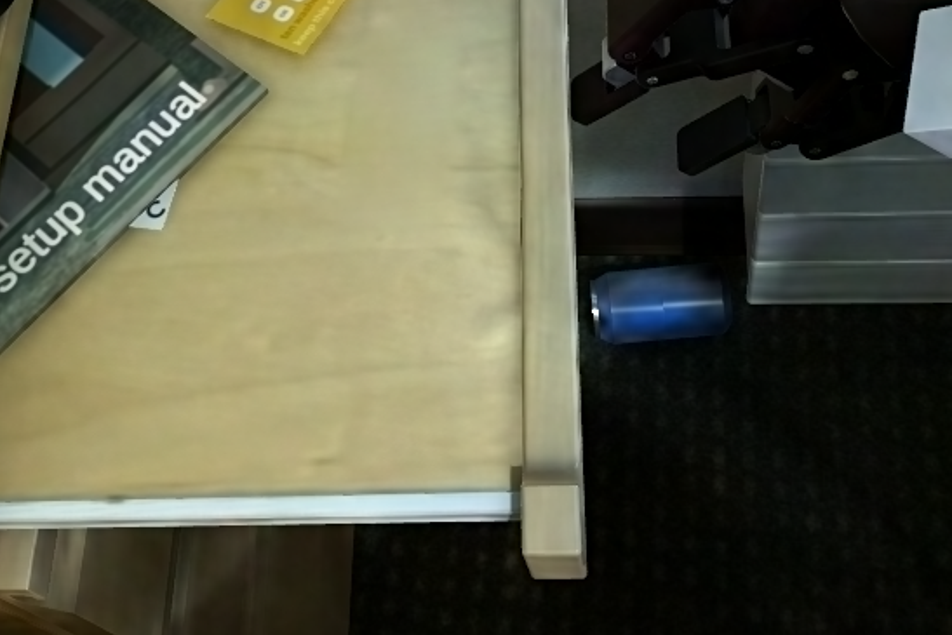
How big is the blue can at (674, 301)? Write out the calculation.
True size: about 12.0 cm
Endpoints: (593, 310), (730, 296)
Apparent size = sqrt((730 - 593)^2 + (310 - 296)^2) = 138 px
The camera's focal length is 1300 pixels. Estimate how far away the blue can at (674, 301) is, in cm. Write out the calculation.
Distance = focal length * true size / apparent size = 1300 * 12.0 / 138 = 113.0 cm
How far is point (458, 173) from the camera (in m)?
0.512
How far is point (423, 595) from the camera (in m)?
1.131
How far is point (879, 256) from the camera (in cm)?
93.9
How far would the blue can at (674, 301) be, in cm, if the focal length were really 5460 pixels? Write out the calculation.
Distance = focal length * true size / apparent size = 5460 * 12.0 / 138 = 474.8 cm
